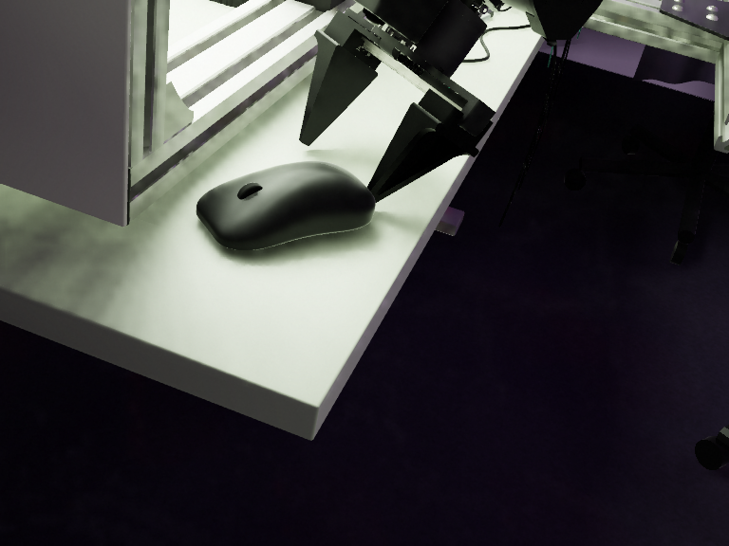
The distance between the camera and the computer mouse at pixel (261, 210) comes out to 2 ft.
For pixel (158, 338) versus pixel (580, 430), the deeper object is pixel (580, 430).
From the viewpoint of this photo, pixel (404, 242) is 2 ft away.
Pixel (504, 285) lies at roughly 6 ft from the camera.
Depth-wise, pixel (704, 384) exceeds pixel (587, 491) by 1 ft.
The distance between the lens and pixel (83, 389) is 5 ft.
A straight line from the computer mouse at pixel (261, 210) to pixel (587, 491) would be 4 ft long.
